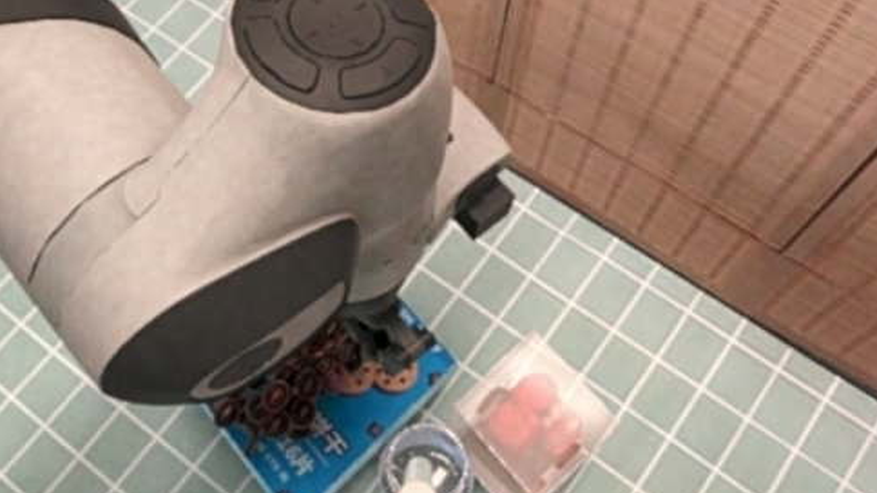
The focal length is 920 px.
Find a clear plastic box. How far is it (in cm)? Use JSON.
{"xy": [515, 428], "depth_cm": 60.2}
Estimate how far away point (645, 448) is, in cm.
69.6
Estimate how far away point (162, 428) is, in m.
0.719
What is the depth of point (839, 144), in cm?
107.7
